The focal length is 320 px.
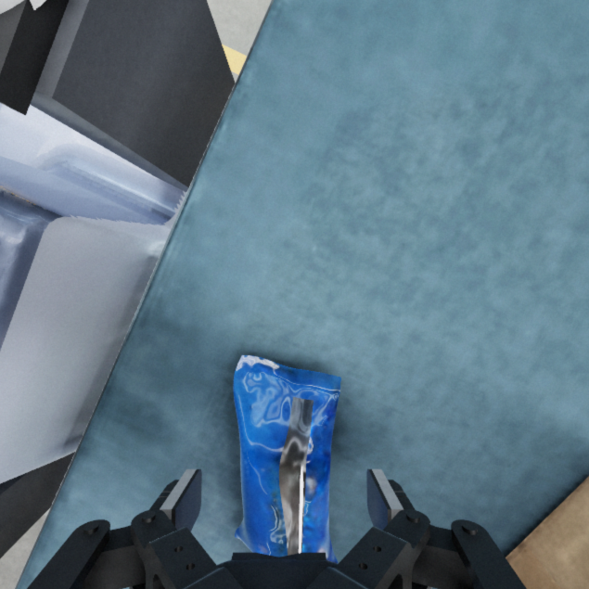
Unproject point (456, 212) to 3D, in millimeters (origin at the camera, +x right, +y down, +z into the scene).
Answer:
(93, -47, 184)

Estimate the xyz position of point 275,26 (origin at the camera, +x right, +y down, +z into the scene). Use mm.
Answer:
(-10, -144, 174)

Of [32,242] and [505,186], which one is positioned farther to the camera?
[32,242]

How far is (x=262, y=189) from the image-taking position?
0.183m

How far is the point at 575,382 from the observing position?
0.642 feet

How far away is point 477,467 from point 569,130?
0.670ft

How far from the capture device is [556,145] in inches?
7.09

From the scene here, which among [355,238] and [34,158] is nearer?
[355,238]

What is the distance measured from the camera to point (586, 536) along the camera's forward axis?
7.16 inches

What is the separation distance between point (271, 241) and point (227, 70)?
29.1 centimetres

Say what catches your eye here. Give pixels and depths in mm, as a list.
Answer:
- blue snack pack (288,428): 164 mm

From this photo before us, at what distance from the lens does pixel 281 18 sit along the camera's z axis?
0.568 feet

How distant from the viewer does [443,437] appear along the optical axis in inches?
7.87

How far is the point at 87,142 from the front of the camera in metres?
0.602

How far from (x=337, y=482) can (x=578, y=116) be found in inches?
9.99

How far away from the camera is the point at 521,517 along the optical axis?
0.206 m

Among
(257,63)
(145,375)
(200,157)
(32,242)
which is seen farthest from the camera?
(200,157)

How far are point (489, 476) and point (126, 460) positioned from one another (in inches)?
8.93
